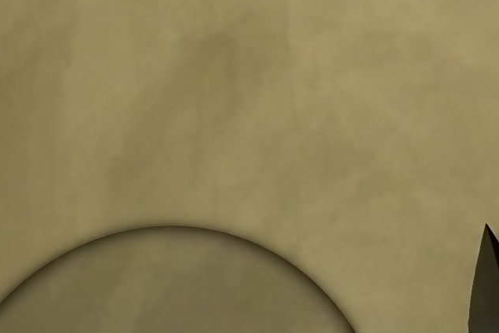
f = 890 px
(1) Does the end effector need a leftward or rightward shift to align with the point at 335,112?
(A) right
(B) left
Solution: A
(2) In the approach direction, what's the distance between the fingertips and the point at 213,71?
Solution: 16 millimeters
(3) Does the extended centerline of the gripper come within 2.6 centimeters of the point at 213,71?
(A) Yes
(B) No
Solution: A
